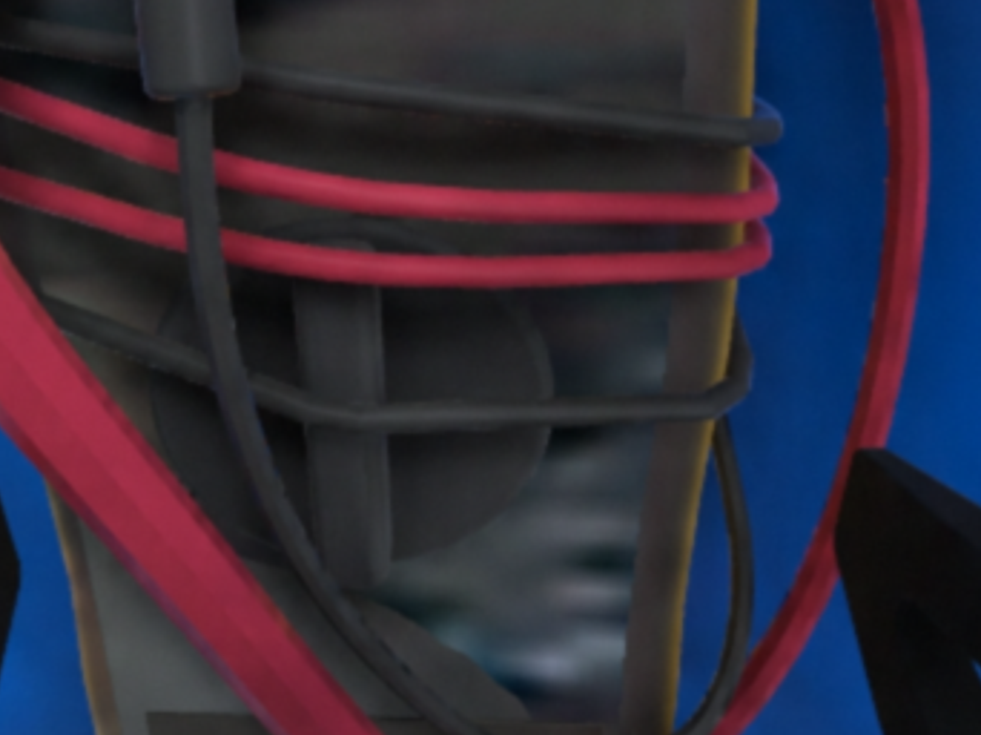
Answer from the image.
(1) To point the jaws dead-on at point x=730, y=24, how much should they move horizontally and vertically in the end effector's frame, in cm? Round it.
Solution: In gripper coordinates, pointing the fingers straight at point x=730, y=24 calls for a shift of 3 centimetres right and 5 centimetres up.
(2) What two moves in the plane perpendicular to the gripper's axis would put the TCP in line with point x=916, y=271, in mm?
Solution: The in-plane displacement from the gripper axis to point x=916, y=271 amounts to 60 millimetres right and 14 millimetres up.
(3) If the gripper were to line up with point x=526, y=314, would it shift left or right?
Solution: For point x=526, y=314, it's right.
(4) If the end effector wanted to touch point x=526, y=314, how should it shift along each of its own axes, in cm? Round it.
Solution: You'd move 1 centimetre right, 2 centimetres up and 1 centimetre forward.
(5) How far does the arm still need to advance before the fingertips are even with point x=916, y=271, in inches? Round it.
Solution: Approximately 1 inch.
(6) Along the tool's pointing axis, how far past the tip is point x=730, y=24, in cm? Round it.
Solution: 1 centimetre from the fingertips.
